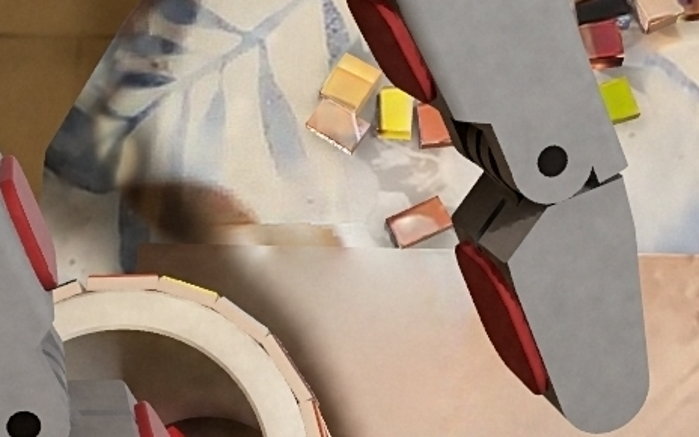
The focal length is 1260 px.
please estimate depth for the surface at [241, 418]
0.428 m
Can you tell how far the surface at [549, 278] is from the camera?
0.239 m
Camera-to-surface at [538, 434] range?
0.446 m
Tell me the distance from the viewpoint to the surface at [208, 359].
0.323 m
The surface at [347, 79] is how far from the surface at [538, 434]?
0.153 m
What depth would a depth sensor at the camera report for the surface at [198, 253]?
0.474 m
